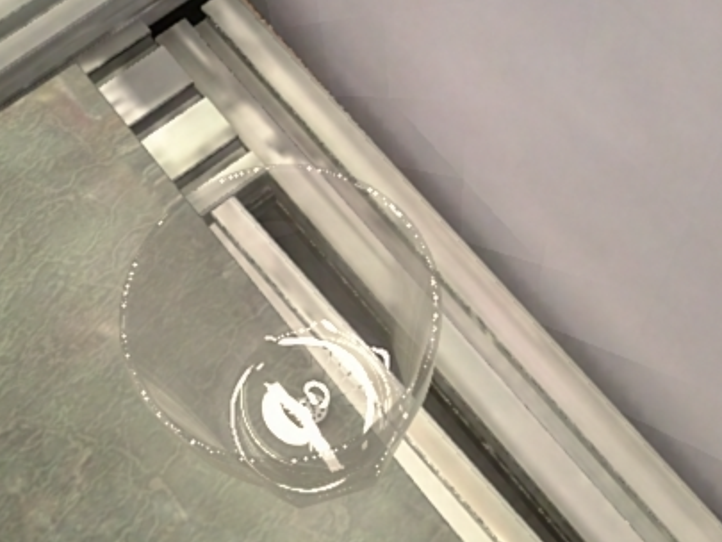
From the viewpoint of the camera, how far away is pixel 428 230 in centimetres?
46.0

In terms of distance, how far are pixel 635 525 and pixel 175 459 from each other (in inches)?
6.21

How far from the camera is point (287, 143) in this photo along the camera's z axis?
1.568ft

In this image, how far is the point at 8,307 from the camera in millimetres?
423

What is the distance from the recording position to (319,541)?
1.266ft

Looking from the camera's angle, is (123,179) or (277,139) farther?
(277,139)

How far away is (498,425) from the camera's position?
430mm

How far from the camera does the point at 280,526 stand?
0.39 m

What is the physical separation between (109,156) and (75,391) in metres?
0.09

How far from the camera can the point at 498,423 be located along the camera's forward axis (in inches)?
16.94

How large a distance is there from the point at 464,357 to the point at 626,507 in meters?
0.07

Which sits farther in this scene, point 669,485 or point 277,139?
point 277,139

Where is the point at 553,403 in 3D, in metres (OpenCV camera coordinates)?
(0.067, 0.046, 0.433)

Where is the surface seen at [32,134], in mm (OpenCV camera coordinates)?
(-121, -50, 449)

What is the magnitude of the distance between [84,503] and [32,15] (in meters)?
0.20

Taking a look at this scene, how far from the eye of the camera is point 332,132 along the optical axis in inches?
18.84
